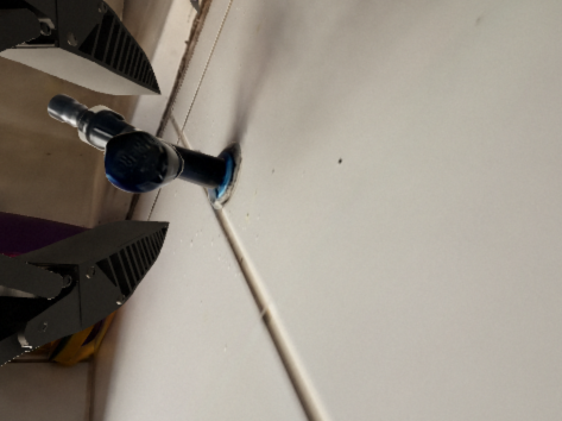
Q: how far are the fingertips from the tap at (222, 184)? About 5.5 centimeters.
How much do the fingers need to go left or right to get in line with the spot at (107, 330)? Left: 18.0 centimeters.
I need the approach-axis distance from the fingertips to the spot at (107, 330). About 21.3 centimeters.
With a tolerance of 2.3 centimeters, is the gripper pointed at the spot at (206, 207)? No.
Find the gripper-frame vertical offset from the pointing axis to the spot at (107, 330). Down: 20.5 centimeters.
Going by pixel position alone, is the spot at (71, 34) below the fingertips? No.
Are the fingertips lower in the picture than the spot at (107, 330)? No.
